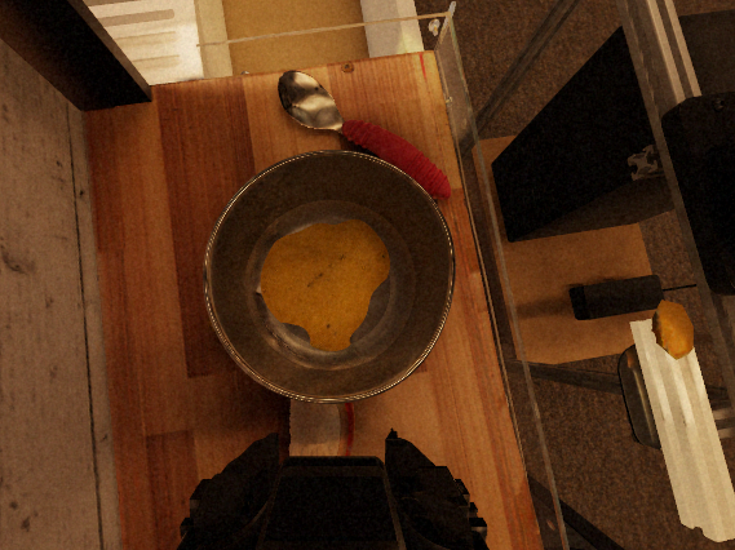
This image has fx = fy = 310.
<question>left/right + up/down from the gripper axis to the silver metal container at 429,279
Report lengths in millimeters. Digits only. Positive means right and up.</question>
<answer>[50, 80]</answer>
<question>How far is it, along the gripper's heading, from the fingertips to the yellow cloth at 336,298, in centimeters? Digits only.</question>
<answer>4.8</answer>
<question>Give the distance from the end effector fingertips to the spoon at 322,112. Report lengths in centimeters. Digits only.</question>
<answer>20.9</answer>
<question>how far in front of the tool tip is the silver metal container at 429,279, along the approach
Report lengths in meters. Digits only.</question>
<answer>0.023</answer>
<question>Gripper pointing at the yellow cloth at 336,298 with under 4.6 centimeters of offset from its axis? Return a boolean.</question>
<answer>False</answer>
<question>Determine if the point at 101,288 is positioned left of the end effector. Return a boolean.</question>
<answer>True</answer>
